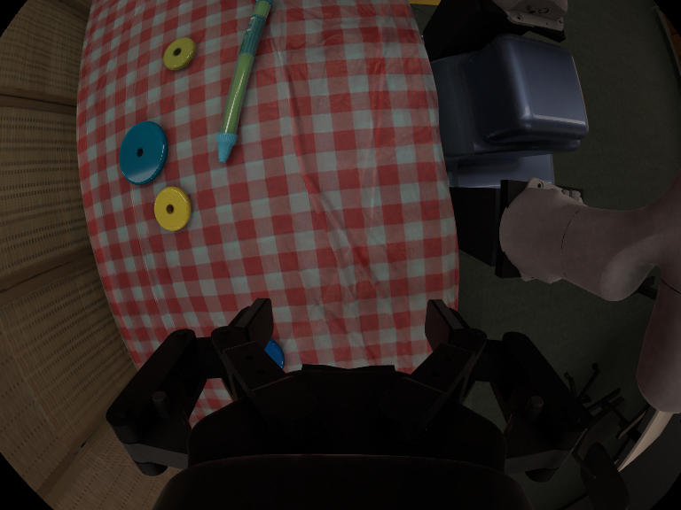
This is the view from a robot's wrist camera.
Please report the distance between the lens and the long green toy at <237, 95>. Answer in millimetres.
Answer: 353
So how far away from us is the teal disc at <148, 140> in this picture? Answer in millimetres.
Answer: 374
What's the camera depth reading for the point at <528, 201>? Answer in millimetres.
Answer: 368
Estimate, in the real 3D scene, the distance from the yellow green disc at <171, 54> to the teal disc at <148, 140>. Answer in millimetres.
Answer: 164
